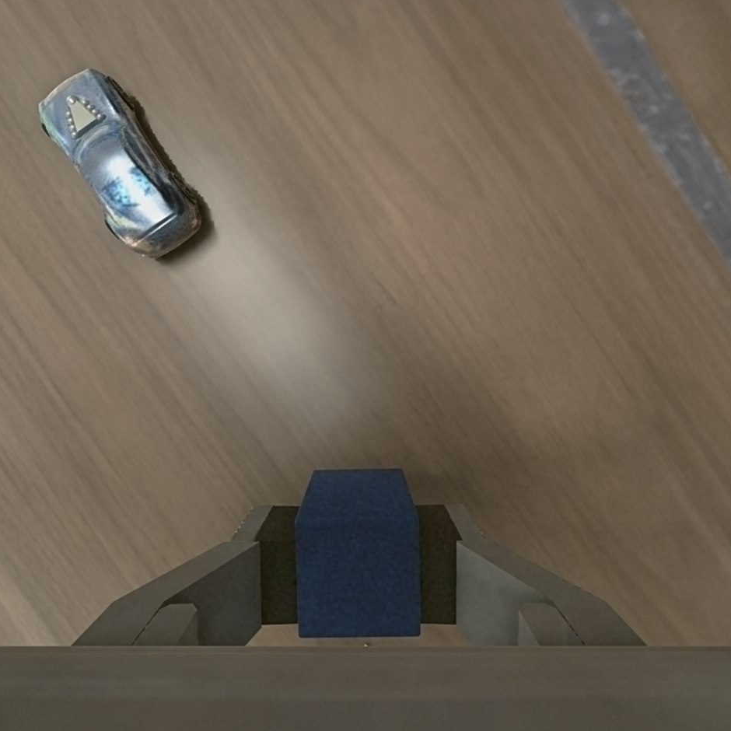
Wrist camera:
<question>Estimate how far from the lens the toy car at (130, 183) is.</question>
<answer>approx. 0.112 m</answer>
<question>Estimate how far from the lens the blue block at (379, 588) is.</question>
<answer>approx. 0.065 m</answer>
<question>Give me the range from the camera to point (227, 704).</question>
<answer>approx. 0.028 m</answer>
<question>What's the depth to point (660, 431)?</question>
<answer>approx. 0.143 m</answer>
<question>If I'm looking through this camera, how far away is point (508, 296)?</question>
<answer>approx. 0.137 m</answer>
